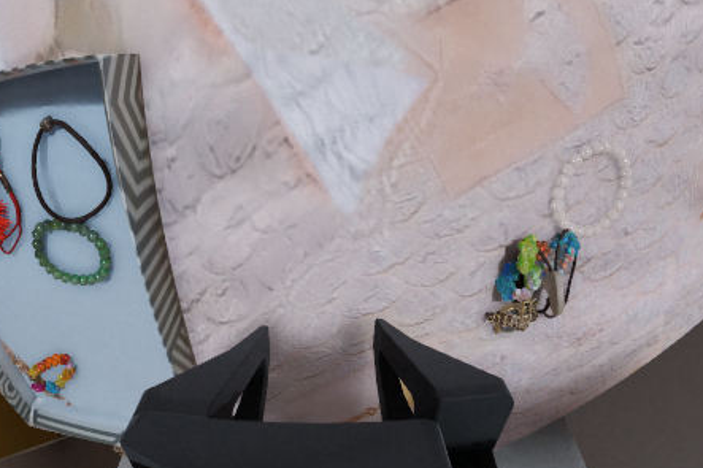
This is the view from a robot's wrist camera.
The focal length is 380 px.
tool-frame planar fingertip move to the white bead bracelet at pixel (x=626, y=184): Right by 8 in / up by 2 in.
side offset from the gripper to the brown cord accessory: Right by 6 in.
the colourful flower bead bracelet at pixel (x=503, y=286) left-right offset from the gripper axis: Right by 5 in.
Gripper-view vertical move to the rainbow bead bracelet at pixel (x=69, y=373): Down.
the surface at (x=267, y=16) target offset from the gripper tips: Left by 1 in / up by 5 in / forward by 2 in.
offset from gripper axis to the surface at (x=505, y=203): Right by 4 in / up by 1 in.
